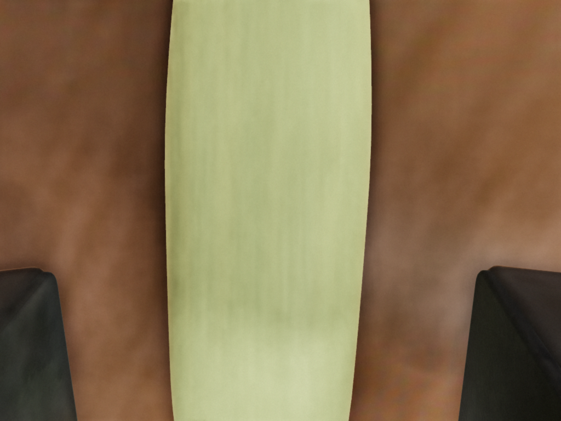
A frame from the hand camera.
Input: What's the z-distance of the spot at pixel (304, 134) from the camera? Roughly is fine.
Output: 5 centimetres
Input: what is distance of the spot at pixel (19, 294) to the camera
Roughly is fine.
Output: 6 centimetres
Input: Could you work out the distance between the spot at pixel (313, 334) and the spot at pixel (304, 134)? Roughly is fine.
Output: 2 centimetres
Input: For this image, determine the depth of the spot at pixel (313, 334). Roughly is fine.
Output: 6 centimetres
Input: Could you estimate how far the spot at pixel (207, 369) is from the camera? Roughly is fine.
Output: 6 centimetres
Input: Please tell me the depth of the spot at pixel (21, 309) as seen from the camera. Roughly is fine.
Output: 6 centimetres
